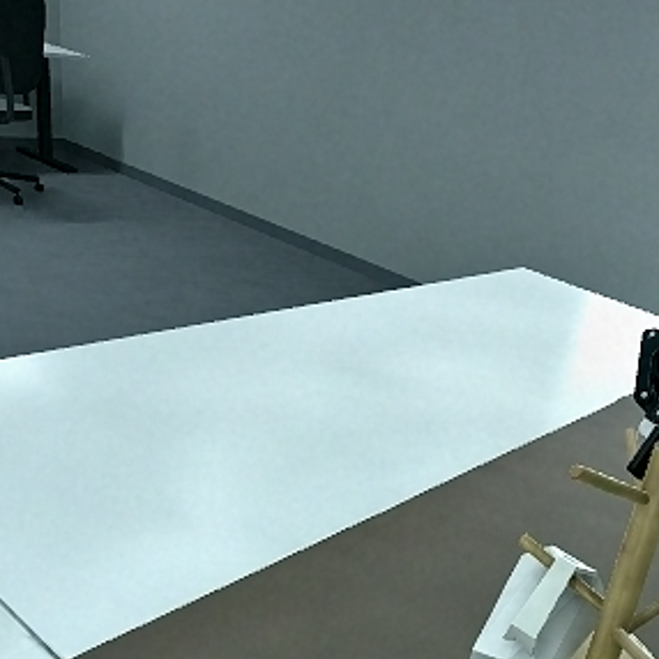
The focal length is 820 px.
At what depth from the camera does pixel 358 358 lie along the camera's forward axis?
143.3 centimetres

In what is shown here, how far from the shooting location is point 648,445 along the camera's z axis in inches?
20.93

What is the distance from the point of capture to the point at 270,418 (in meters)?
1.180

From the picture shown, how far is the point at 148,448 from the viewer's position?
106.5cm

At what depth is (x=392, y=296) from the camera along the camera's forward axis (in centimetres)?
179.6

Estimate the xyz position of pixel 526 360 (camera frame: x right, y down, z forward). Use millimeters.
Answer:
(377, 61, 1526)

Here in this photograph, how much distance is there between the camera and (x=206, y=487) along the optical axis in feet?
3.249

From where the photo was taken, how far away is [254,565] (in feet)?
2.801

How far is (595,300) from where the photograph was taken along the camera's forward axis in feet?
6.517

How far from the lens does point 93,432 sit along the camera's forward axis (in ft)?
3.576
